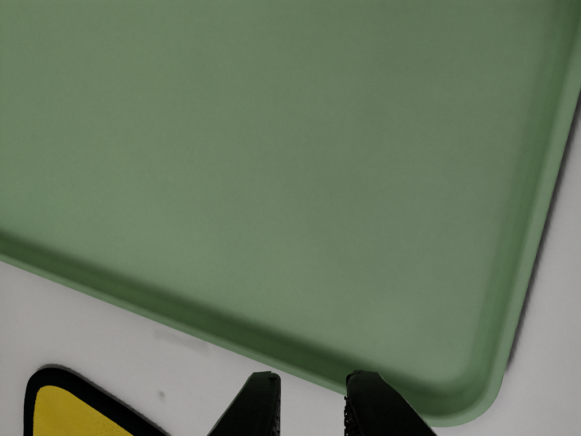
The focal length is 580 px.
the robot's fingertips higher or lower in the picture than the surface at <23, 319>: lower
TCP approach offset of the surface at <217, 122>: 18.5 cm
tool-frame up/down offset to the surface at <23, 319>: 12.5 cm down
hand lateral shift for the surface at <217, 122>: 4.4 cm left
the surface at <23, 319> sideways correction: 20.2 cm left
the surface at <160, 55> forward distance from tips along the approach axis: 19.7 cm
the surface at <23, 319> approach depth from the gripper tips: 27.2 cm
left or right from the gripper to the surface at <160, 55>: left
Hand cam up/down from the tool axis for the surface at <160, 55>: up
